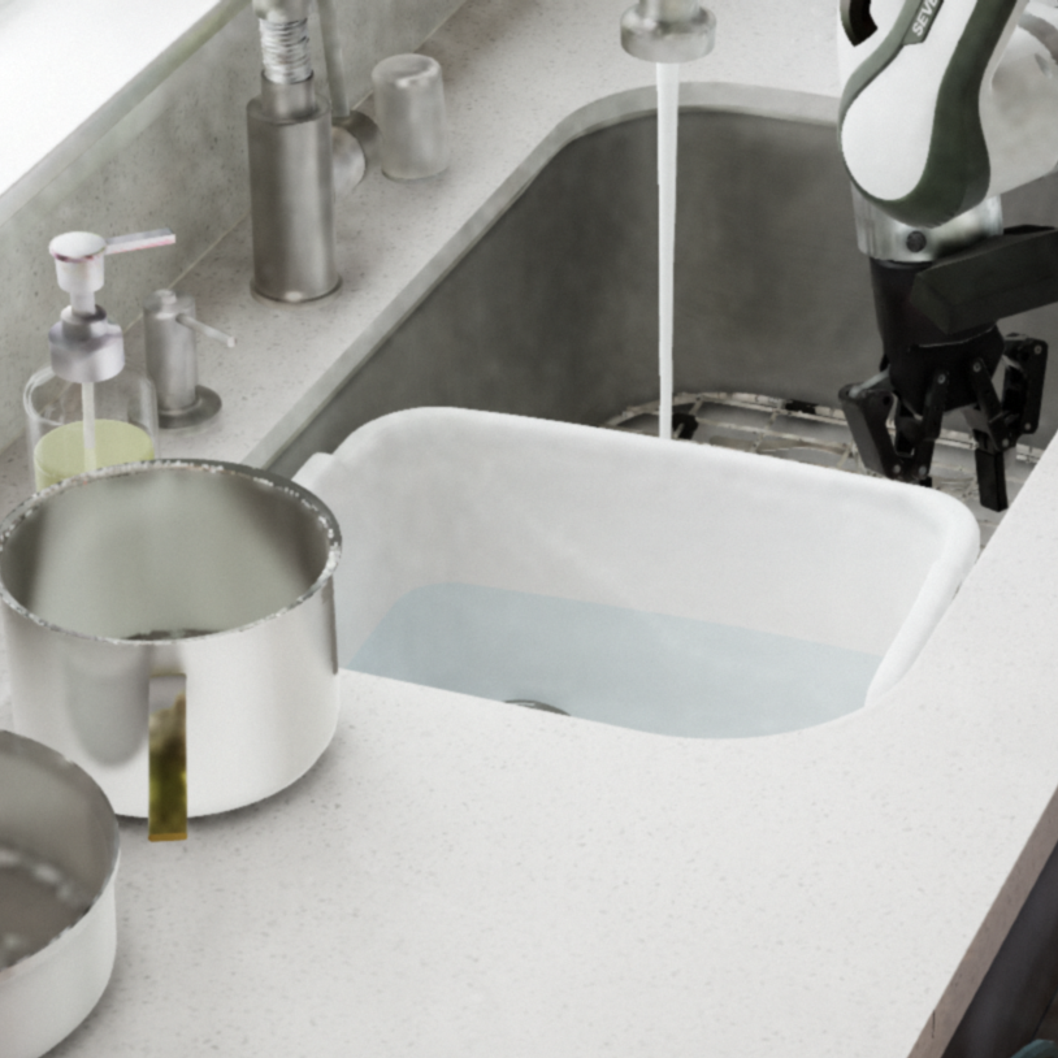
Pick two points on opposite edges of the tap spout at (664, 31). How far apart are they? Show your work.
Real size ≈ 5.3 cm
Opposite edges: (620, 31), (716, 31)
Size in pixels = 716 - 620 = 96 px
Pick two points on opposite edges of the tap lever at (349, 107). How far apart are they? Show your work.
Real size ≈ 9.2 cm
Opposite edges: (319, 21), (372, 172)
Size in pixels = √((372 - 319)² + (172 - 21)²) = 160 px
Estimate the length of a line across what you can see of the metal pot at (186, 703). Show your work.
Real size ≈ 15.7 cm
Opposite edges: (9, 677), (335, 619)
Size in pixels = √((335 - 9)² + (677 - 619)²) = 331 px
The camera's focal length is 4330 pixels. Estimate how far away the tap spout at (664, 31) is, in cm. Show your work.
Distance from the camera = focal length · real size / size in pixels = 4330 · 5.3 / 96 = 239.1 cm
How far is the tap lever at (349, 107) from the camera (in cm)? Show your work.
Distance from the camera = focal length · real size / size in pixels = 4330 · 9.2 / 160 = 249.0 cm
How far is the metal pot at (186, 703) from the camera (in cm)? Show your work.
Distance from the camera = focal length · real size / size in pixels = 4330 · 15.7 / 331 = 205.4 cm
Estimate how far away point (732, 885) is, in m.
2.018
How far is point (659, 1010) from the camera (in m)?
1.939
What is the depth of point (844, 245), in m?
2.776
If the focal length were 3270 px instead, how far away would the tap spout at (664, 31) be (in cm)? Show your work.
Distance from the camera = focal length · real size / size in pixels = 3270 · 5.3 / 96 = 180.5 cm
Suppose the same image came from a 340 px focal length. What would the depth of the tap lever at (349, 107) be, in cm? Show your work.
Distance from the camera = focal length · real size / size in pixels = 340 · 9.2 / 160 = 19.5 cm
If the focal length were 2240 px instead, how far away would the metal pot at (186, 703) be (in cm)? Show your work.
Distance from the camera = focal length · real size / size in pixels = 2240 · 15.7 / 331 = 106.2 cm
